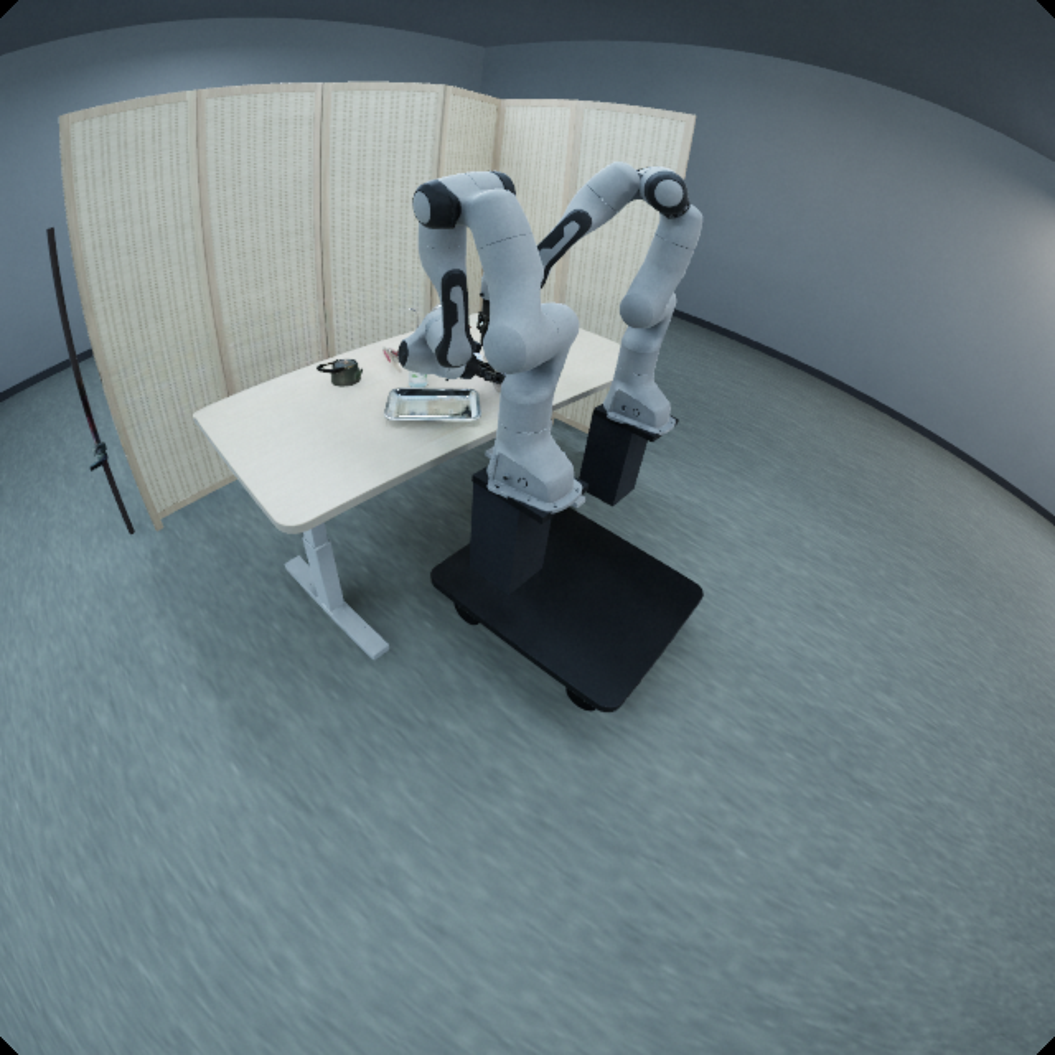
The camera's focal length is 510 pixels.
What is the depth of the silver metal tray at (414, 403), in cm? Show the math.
Physical span ~ 26.2 cm
Edges: (385, 404), (479, 404)
Span in the image = 479 - 385 = 94 px
Distance from the camera = focal length * physical span / span in the image = 510 * 26.2 / 94 = 142.1 cm
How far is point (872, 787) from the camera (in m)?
1.289
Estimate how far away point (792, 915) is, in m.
0.987
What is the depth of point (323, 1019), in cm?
71.2
